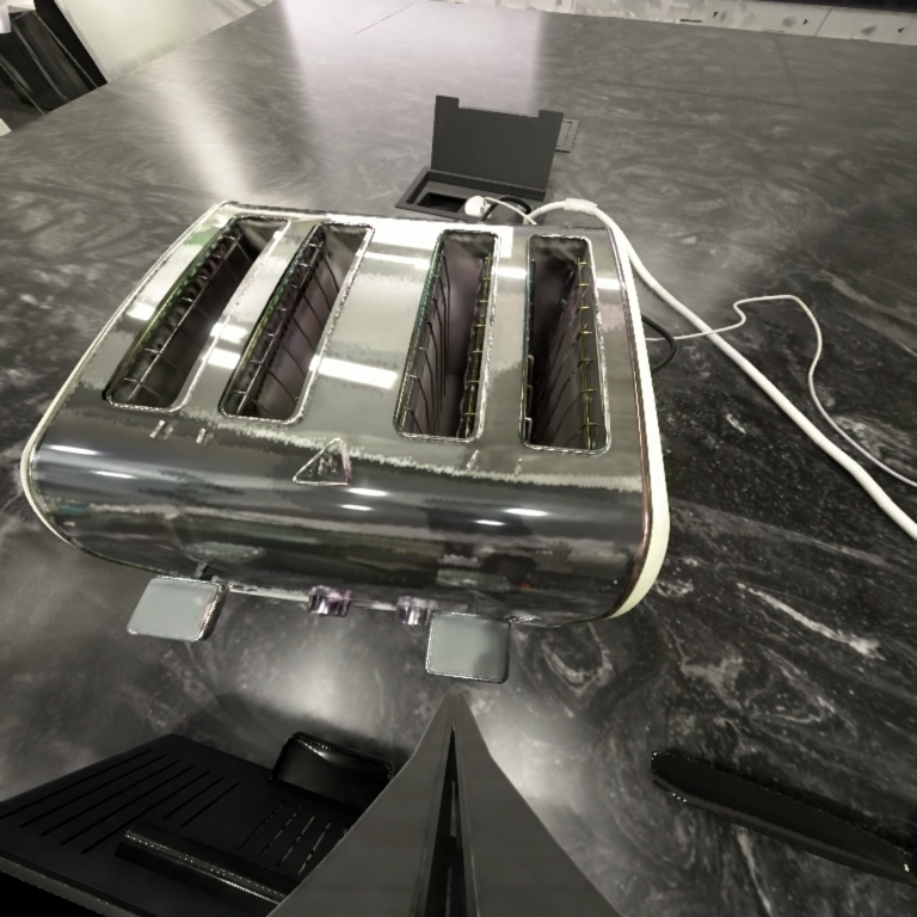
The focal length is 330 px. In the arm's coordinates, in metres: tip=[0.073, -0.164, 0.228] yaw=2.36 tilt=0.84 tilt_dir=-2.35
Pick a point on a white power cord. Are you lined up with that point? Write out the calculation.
White power cord: pixel (912, 525)
Going straight down, the gripper lands at: (455, 651)
Error right in the image ≈ 0.390 m
Error up in the image ≈ 0.094 m
Image right, in the arm's axes = (cos(yaw), sin(yaw)) = (cos(2.36), sin(2.36)) = (-0.710, 0.704)
Image up, in the arm's axes = (-sin(yaw), cos(yaw)) = (-0.704, -0.710)
Move = error right × image right + error up × image up = 0.390 × (-0.710, 0.704) + 0.094 × (-0.704, -0.710) = (-0.343, 0.208) m
Goal = tip + move = (0.073, -0.164) + (-0.343, 0.208) = (-0.270, 0.044) m
Length of the move = √((-0.343)² + 0.208²) = 0.401 m
Lined up (within 0.02 m)? 0.401 ≥ 0.02, so no
